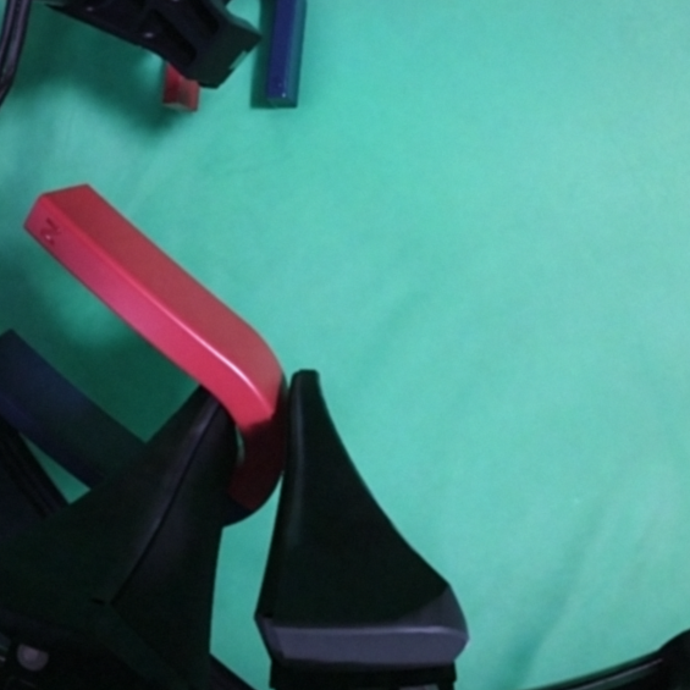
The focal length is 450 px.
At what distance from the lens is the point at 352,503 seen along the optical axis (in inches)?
2.51

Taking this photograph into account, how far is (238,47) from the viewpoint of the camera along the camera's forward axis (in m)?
0.102

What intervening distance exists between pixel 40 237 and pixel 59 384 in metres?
0.048

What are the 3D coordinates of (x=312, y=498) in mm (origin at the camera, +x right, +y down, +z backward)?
(-5, 23, -65)

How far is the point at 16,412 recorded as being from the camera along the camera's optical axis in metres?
0.090

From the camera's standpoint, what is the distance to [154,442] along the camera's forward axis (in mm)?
76

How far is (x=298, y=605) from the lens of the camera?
0.140 ft

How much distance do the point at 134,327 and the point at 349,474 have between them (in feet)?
0.161

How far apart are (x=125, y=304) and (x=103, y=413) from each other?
49mm

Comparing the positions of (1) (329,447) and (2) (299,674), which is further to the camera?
(1) (329,447)

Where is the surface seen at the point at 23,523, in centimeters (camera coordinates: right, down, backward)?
(-33.6, 19.7, -36.8)

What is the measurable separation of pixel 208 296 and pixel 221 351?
0.058ft

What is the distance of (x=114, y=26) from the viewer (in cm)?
9.9

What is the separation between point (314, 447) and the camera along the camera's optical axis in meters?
0.077

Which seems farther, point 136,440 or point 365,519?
point 136,440

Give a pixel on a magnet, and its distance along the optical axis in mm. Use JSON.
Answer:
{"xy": [89, 239], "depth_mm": 74}

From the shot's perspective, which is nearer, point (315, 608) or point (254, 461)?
point (315, 608)

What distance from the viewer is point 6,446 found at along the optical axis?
1.157ft
